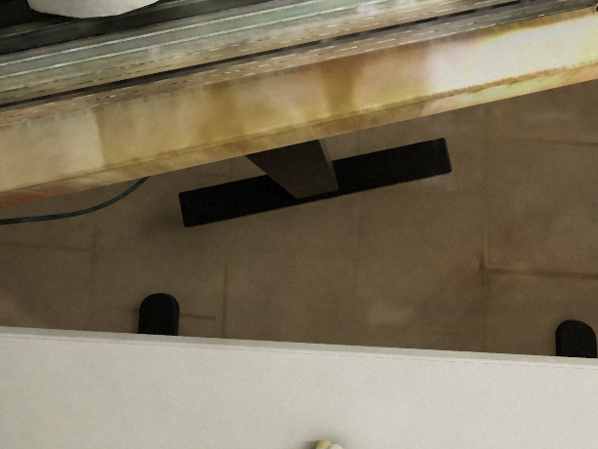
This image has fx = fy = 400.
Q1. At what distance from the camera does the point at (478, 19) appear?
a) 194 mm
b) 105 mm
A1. a

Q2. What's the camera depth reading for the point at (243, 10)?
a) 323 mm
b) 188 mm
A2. b

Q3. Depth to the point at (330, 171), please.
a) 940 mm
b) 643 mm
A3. b

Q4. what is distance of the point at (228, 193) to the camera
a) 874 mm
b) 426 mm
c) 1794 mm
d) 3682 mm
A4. a

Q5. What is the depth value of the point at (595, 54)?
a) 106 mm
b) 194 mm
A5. b

